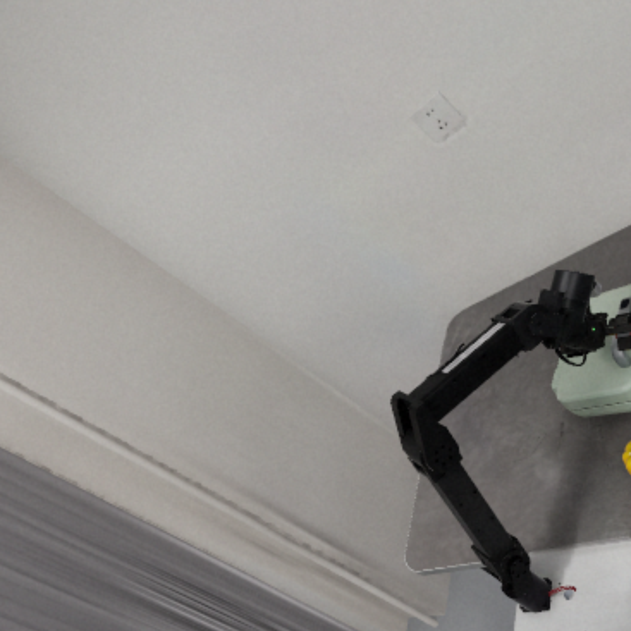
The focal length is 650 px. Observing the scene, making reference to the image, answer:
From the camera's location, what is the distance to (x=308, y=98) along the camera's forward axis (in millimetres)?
1496

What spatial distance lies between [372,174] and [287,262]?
1.336 feet

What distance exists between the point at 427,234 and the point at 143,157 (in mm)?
765

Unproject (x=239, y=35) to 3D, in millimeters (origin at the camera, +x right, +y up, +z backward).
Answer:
(-160, 586, -1426)

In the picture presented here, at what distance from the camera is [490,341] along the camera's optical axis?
993mm

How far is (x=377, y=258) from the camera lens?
179.8cm

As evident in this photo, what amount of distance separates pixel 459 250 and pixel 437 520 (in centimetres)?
69.1

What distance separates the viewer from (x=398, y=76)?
55.40 inches

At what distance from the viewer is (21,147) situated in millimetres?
1817

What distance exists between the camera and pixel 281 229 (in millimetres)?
1806

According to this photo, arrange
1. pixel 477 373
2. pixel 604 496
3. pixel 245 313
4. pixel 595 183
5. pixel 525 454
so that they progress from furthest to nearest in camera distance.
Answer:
pixel 245 313, pixel 595 183, pixel 525 454, pixel 604 496, pixel 477 373

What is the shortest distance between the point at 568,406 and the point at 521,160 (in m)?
0.568

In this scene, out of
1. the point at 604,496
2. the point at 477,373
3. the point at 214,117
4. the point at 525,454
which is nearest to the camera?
the point at 477,373

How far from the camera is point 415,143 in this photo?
59.52 inches

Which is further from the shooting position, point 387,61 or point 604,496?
point 387,61

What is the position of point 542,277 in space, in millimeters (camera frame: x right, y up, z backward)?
(571, 92, -1662)

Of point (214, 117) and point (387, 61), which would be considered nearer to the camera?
point (387, 61)

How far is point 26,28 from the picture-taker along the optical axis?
1.541 m

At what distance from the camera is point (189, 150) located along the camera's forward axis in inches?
66.26

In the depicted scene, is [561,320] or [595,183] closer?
[561,320]

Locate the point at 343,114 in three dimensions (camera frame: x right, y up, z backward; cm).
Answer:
(6.1, 44.6, -150.3)

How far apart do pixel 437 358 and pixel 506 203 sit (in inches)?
24.63

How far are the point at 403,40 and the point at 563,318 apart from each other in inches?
26.66
